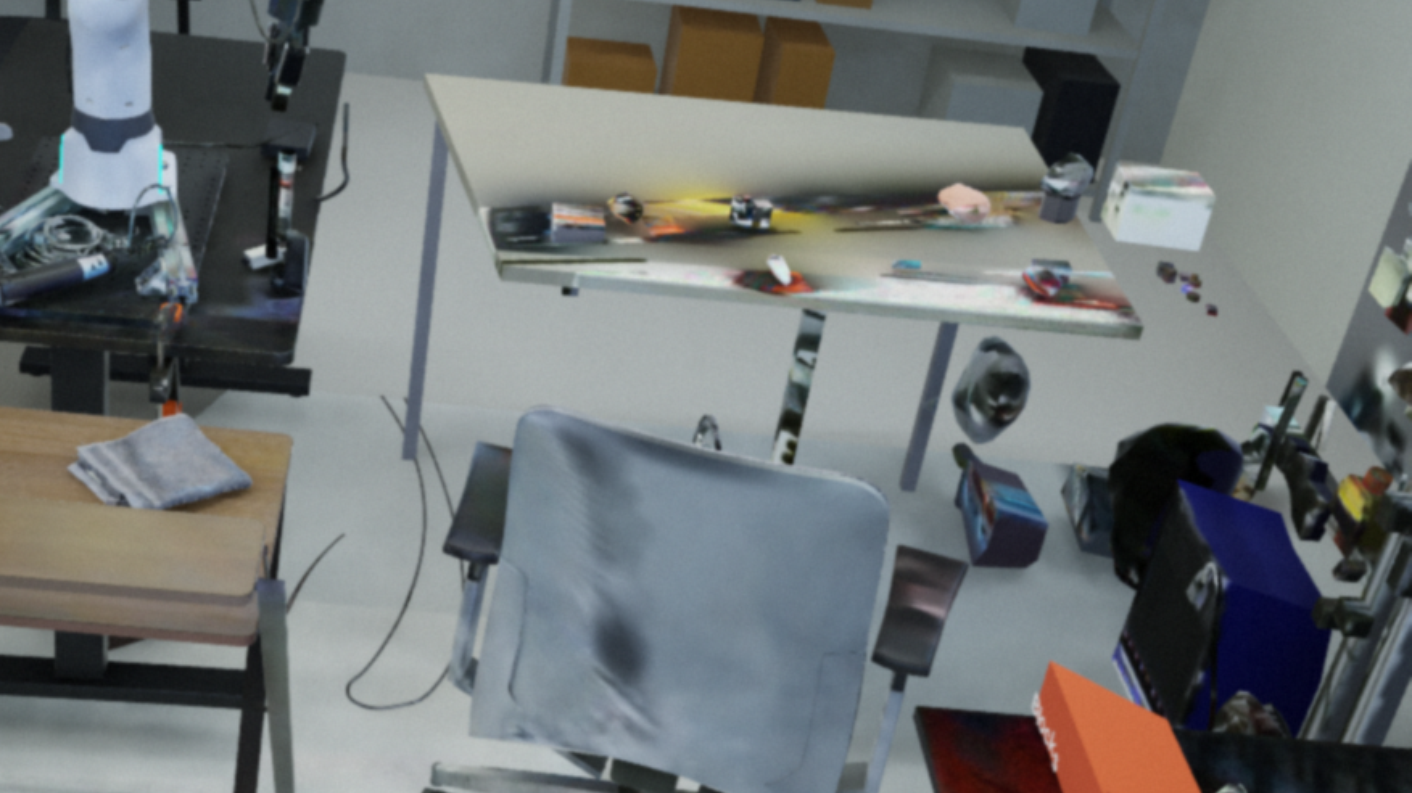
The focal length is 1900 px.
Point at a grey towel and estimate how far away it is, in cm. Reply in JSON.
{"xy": [195, 467], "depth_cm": 246.5}
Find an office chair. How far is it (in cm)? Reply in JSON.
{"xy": [659, 647], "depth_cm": 239.8}
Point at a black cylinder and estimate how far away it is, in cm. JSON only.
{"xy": [4, 287], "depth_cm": 259.6}
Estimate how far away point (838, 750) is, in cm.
247.8
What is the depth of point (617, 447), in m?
2.204
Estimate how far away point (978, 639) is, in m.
3.624
